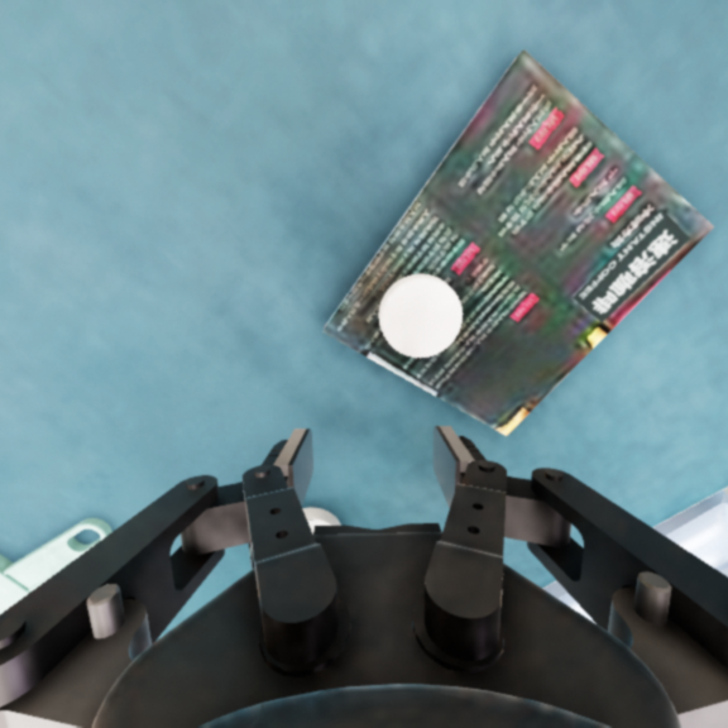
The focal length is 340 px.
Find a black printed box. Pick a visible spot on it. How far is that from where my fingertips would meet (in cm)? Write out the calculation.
Where the fingertips would meet: pixel (373, 451), depth ≈ 15.2 cm
Black printed box: pixel (532, 292), depth ≈ 16.5 cm
Forward = object depth - fingertip depth = 16.5 - 15.2 = 1.3 cm
Right of the fingertips ≈ 7.7 cm
Down from the fingertips ≈ -7.2 cm
Total distance = sqrt(forward^2 + right^2 + down^2) = sqrt(1.3^2 + 7.7^2 + (-7.2)^2) = 10.6 cm
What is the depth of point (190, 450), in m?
0.21
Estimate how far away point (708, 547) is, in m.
0.30
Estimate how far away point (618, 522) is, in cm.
8.2
